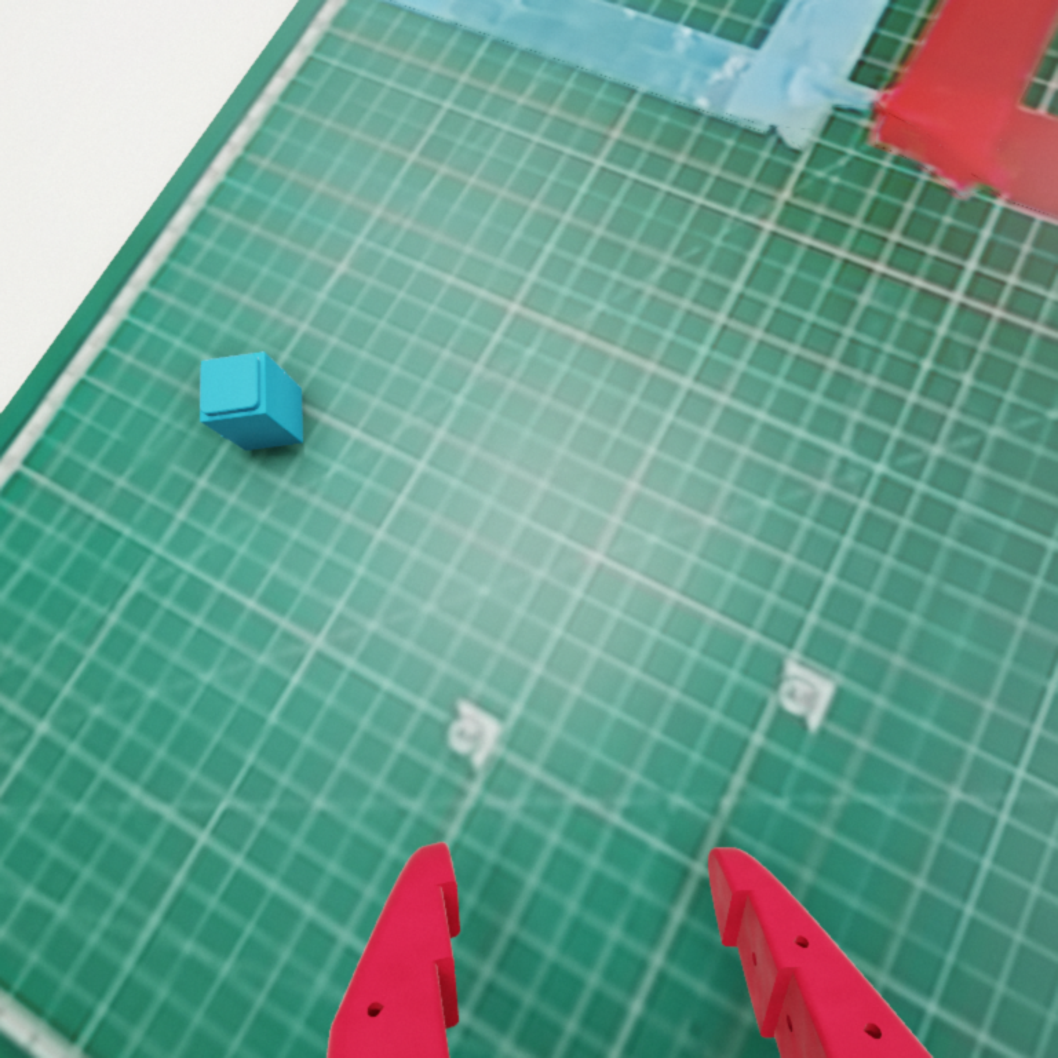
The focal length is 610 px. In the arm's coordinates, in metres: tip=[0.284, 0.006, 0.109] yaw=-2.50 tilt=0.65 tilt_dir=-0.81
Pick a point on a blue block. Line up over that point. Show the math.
Blue block: pixel (229, 393)
Spot straight below the gripper: (594, 789)
Error right in the image ~ -0.081 m
Error up in the image ~ 0.087 m
Image right, in the arm's axes = (cos(yaw), sin(yaw)) = (cos(-2.50), sin(-2.50)) = (-0.801, -0.598)
Image up, in the arm's axes = (-sin(yaw), cos(yaw)) = (0.598, -0.801)
Move = error right * image right + error up * image up = -0.081 * (-0.801, -0.598) + 0.087 * (0.598, -0.801) = (0.117, -0.021) m
Goal = tip + move = (0.284, 0.006) + (0.117, -0.021) = (0.401, -0.015) m
Length of the move = sqrt(0.117**2 + (-0.021)**2) = 0.119 m
Already lined up (within 0.02 m)? 0.119 >= 0.02, so no
